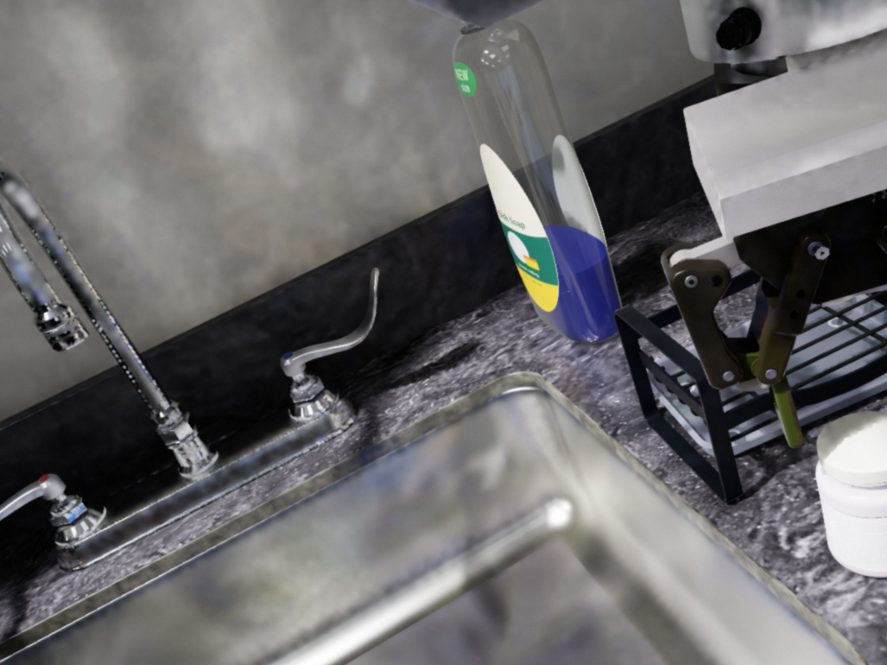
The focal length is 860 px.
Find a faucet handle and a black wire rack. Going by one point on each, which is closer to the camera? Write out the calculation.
Faucet handle: pixel (55, 487), depth ≈ 64.1 cm
Black wire rack: pixel (710, 408), depth ≈ 44.2 cm
Comparison: 44.2 < 64.1
Closer: black wire rack
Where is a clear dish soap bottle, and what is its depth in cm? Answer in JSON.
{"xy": [553, 176], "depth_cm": 59.9}
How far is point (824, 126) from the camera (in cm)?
22.4
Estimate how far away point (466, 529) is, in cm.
72.4
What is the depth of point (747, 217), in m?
0.233
